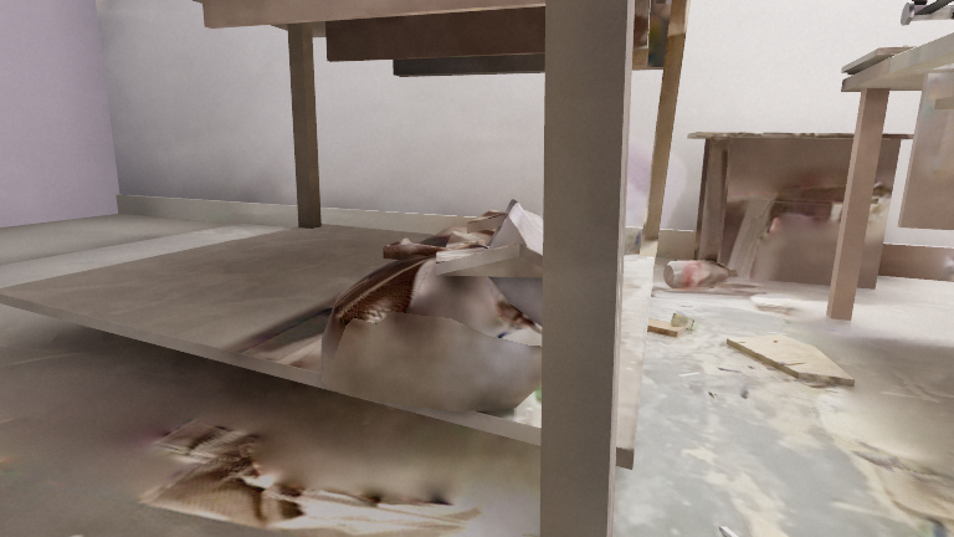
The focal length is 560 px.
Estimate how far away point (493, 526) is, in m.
0.545
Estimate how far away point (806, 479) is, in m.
0.635
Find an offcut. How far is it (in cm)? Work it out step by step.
Location: (780, 352)
Edges: (752, 336), (854, 386)
Size in pixels = √((854 - 752)² + (386 - 336)²) = 114 px
Real size ≈ 20.3 cm
Distance from the camera = focal length · real size / size in pixels = 560 · 20.3 / 114 = 99.7 cm
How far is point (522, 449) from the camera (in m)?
0.686
